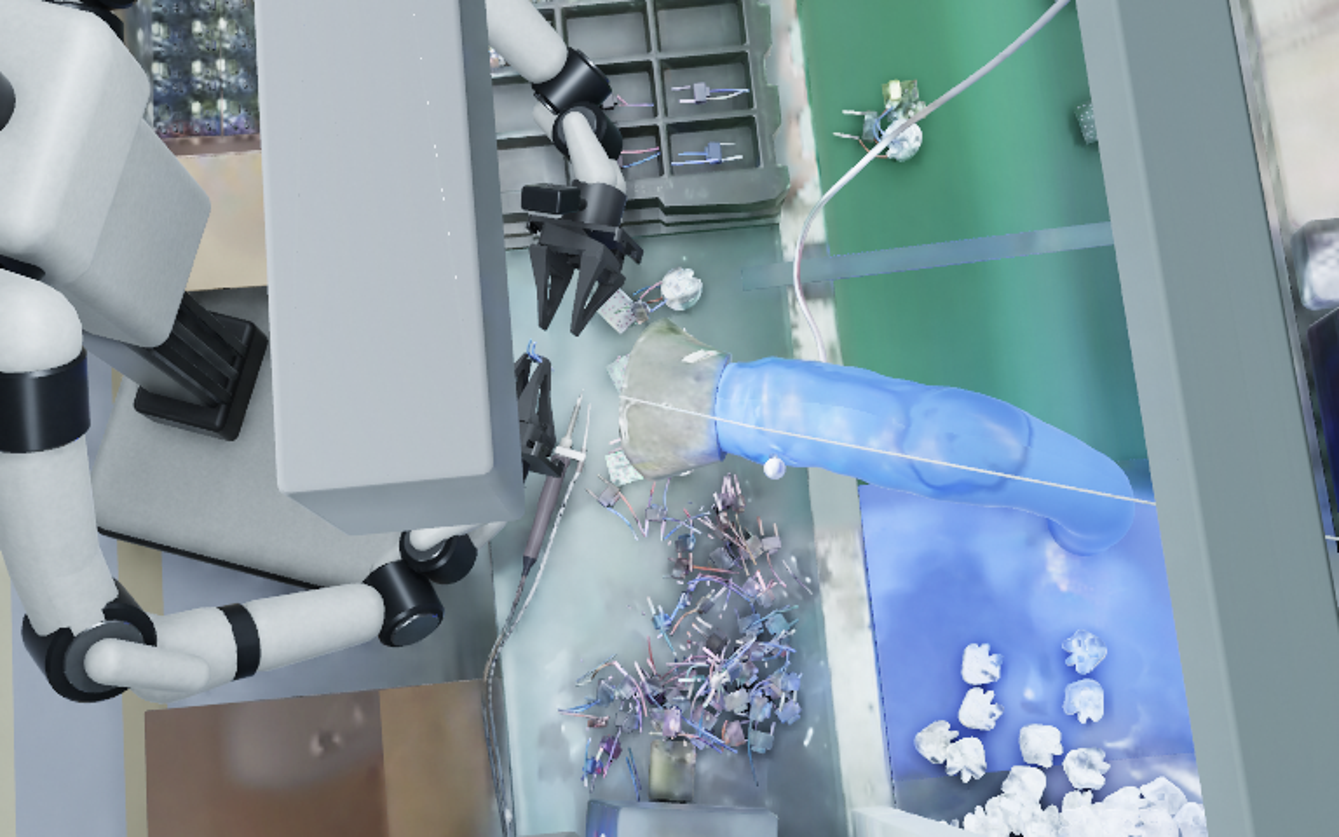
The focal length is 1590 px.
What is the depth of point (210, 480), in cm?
221.1
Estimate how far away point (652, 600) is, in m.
1.630
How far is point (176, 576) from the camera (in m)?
2.387
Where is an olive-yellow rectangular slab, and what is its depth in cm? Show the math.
Position in the image: (666, 773)
Endpoints: (670, 800), (673, 741)
Apparent size = sqrt((673 - 670)^2 + (800 - 741)^2) = 59 px
Physical size: about 5.7 cm
Distance = focal length * physical size / apparent size = 1590 * 5.7 / 59 = 153.6 cm
